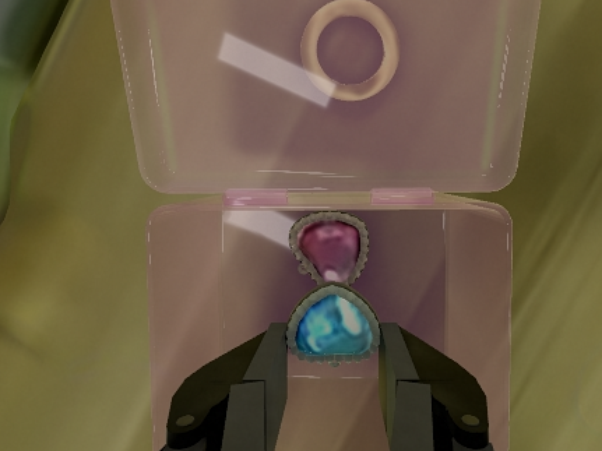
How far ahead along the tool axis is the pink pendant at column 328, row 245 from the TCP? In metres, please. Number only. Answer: 0.011
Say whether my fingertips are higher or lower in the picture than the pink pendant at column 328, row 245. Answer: lower
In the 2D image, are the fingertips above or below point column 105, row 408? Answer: above
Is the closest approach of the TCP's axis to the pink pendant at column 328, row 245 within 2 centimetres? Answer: no
